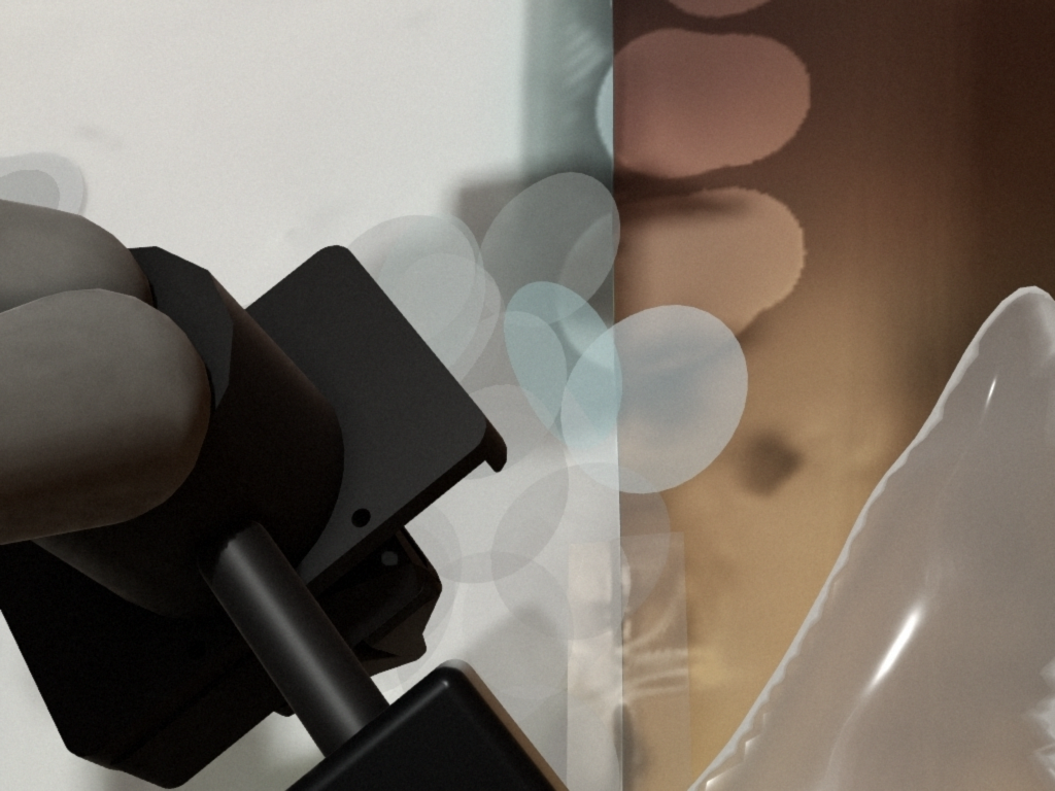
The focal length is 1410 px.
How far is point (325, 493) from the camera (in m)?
0.271
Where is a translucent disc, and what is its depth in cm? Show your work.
Location: (703, 381)
Endpoints: (596, 481), (718, 319)
Apparent span = √((718 - 596)² + (481 - 319)²) = 203 px
Actual span ≈ 6.5 cm
Depth = focal length × actual span / apparent span = 1410 × 6.5 / 203 = 45.1 cm
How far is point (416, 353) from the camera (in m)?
0.286
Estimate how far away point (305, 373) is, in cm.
29.2
